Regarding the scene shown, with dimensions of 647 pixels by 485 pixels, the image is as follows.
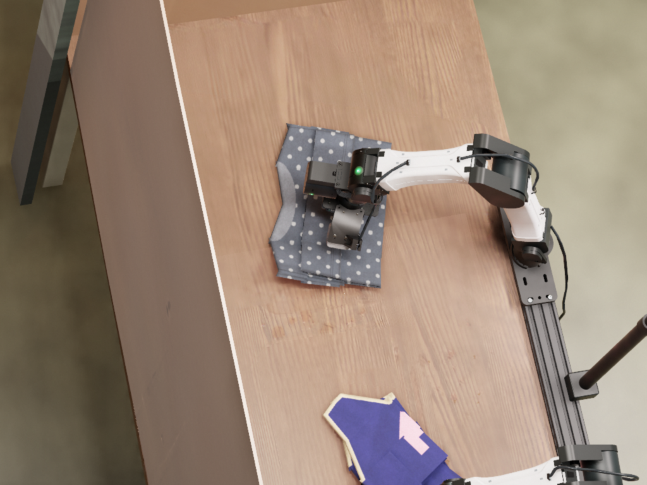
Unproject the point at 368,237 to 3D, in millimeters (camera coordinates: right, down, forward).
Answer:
(83, -9, 4510)

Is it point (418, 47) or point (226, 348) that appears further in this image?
point (418, 47)

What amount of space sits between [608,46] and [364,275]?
1.33 m

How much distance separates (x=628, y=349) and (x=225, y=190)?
2.664 feet

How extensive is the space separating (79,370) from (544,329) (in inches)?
42.89

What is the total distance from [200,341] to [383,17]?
1214 mm

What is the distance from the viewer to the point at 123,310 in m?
4.29

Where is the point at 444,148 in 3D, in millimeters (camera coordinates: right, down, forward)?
(227, -176, 4604)

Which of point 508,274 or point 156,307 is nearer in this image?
point 156,307

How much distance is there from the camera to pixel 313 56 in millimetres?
4611

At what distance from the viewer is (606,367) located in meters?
4.31

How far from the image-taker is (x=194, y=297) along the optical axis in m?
3.63

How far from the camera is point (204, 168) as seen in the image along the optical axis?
4502 mm

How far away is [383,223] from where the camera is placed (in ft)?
14.85

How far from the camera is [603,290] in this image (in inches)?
211.65

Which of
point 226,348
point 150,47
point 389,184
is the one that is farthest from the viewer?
point 389,184

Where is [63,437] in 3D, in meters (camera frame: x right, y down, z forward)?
(-0.535, 0.401, 5.050)

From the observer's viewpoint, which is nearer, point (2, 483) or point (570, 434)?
point (570, 434)

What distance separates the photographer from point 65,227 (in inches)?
204.29

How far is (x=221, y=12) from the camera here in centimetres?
457.5

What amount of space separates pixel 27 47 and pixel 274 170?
989mm

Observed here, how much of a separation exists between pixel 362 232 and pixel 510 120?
1143 mm

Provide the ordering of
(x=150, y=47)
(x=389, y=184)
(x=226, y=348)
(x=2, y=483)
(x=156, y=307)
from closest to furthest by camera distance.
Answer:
1. (x=226, y=348)
2. (x=150, y=47)
3. (x=156, y=307)
4. (x=389, y=184)
5. (x=2, y=483)
